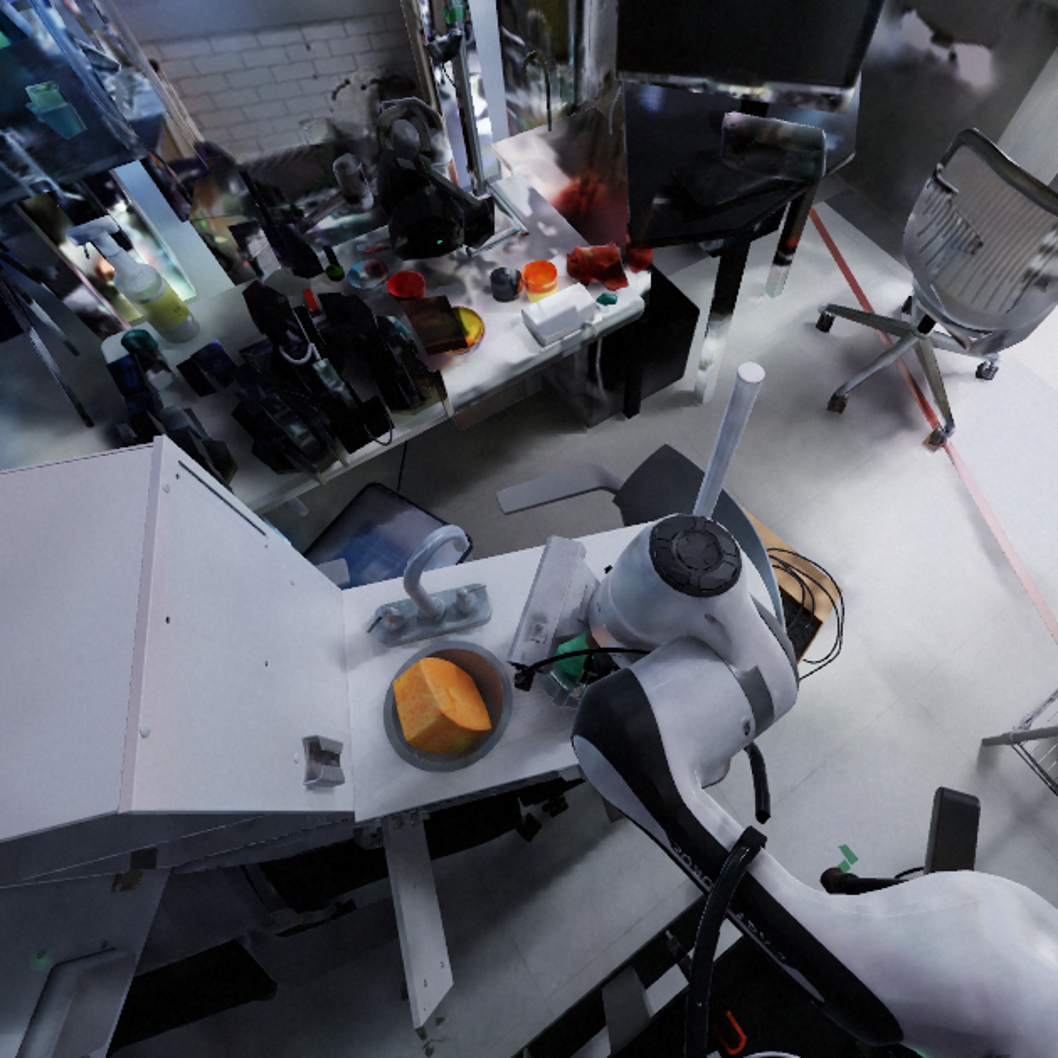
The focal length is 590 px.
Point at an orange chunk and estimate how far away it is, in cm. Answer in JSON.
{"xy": [444, 725], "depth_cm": 71.5}
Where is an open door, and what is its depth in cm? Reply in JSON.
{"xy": [412, 899], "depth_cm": 79.7}
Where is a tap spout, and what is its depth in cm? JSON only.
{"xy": [429, 542], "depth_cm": 69.0}
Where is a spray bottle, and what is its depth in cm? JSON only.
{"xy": [158, 298], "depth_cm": 125.9}
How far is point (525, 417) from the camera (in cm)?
203.4
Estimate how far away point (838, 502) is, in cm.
193.4
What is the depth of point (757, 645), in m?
0.43
